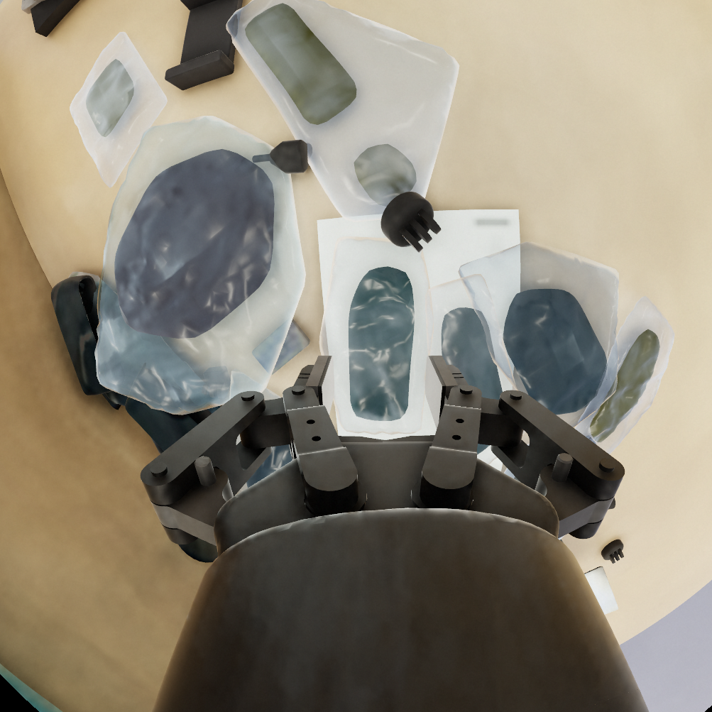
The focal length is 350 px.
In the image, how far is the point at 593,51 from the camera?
123mm

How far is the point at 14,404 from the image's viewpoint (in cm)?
13.7

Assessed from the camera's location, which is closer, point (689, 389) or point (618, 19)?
point (618, 19)

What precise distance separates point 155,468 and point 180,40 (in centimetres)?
23.8

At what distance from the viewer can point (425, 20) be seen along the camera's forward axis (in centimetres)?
12.9

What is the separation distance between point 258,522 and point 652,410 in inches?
11.82

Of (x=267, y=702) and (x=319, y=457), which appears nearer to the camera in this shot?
(x=267, y=702)

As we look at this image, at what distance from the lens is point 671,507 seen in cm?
26.1

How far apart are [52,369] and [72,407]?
0.030m

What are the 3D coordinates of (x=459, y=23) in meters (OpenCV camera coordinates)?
(0.057, -0.188, 0.129)

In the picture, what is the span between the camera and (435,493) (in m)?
0.071

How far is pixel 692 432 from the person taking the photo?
223mm

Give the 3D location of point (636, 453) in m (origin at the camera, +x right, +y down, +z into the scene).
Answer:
(0.241, 0.091, 0.229)

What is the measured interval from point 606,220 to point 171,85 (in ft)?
0.929

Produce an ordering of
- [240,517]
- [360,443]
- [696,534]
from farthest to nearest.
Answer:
[696,534]
[360,443]
[240,517]

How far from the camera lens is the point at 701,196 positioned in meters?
0.149

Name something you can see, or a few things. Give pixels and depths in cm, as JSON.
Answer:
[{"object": "large translucent bag", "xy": [201, 234], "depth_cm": 15.7}]

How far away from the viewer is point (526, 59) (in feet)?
0.438
